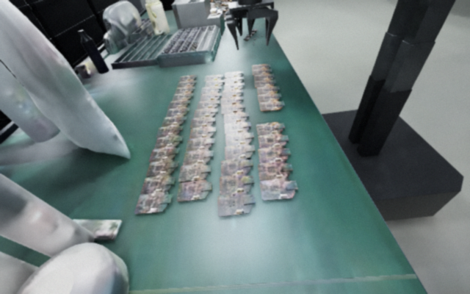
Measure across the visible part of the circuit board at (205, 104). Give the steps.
True size ≈ 6.4 cm
Edges: (197, 105), (220, 103)
Size in the image = √((220 − 197)² + (105 − 103)²) = 23 px
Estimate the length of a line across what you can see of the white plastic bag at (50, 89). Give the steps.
True size ≈ 9.1 cm
Edges: (34, 102), (74, 72)
Size in the image = √((74 − 34)² + (102 − 72)²) = 50 px
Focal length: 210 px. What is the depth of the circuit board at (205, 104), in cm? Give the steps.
Distance from the camera = focal length × true size / size in the image = 210 × 6.4 / 23 = 58.4 cm
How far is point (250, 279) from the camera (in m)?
0.269
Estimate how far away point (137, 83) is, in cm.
73.1
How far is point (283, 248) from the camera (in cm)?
29.1
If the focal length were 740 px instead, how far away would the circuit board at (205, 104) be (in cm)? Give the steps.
Distance from the camera = focal length × true size / size in the image = 740 × 6.4 / 23 = 205.9 cm
